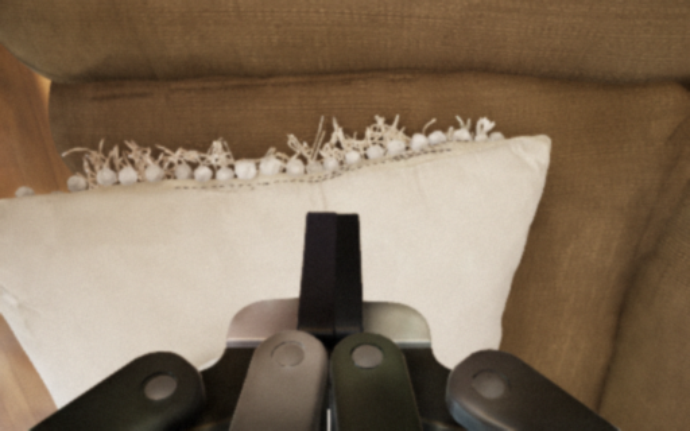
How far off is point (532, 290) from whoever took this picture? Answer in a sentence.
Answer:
From the viewpoint of this photo, point (532, 290) is 64.9 centimetres away.
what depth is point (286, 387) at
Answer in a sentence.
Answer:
The camera sees point (286, 387) at a depth of 8.9 centimetres.
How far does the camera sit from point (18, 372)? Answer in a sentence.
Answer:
Seen from the camera, point (18, 372) lies at a depth of 134.0 centimetres.
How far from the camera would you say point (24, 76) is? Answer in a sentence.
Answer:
The depth of point (24, 76) is 97.8 centimetres.
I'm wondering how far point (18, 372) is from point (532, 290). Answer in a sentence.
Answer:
A string stretched from point (532, 290) to point (18, 372) would measure 119.4 centimetres.
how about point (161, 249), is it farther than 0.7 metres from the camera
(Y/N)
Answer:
N
